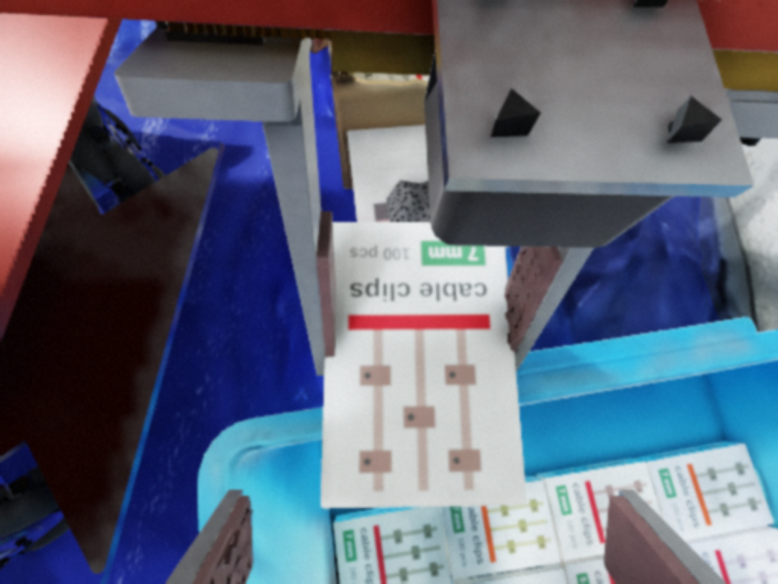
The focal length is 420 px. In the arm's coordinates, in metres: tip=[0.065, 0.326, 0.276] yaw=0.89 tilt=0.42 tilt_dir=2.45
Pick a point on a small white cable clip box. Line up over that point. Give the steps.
Small white cable clip box: pixel (383, 396)
Going straight down, the gripper lands at: (397, 437)
Offset right in the image ~ -0.012 m
Offset up in the image ~ 0.033 m
Image right, in the arm's axes = (cos(yaw), sin(yaw)) = (cos(0.89), sin(0.89)) = (0.629, 0.777)
Image up, in the arm's axes = (-sin(yaw), cos(yaw)) = (-0.777, 0.629)
Move = offset right * image right + offset up * image up = -0.012 * (0.629, 0.777) + 0.033 * (-0.777, 0.629) = (-0.033, 0.011) m
New position = tip + move = (0.065, 0.326) + (-0.033, 0.011) = (0.032, 0.337) m
Distance to move = sqrt((-0.033)**2 + 0.011**2) = 0.035 m
Lined up already (within 0.02 m)? 0.035 >= 0.02, so no
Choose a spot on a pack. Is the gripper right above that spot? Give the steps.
Pack: pixel (678, 478)
Going straight down, the gripper lands at: (397, 437)
Offset right in the image ~ 0.253 m
Offset up in the image ~ -0.034 m
Image right, in the arm's axes = (cos(yaw), sin(yaw)) = (cos(0.89), sin(0.89)) = (0.629, 0.777)
Image up, in the arm's axes = (-sin(yaw), cos(yaw)) = (-0.777, 0.629)
Move = offset right * image right + offset up * image up = 0.253 * (0.629, 0.777) + (-0.034) * (-0.777, 0.629) = (0.186, 0.175) m
New position = tip + move = (0.065, 0.326) + (0.186, 0.175) = (0.251, 0.501) m
Distance to move = sqrt(0.186**2 + 0.175**2) = 0.255 m
Lined up (within 0.02 m)? 0.255 >= 0.02, so no
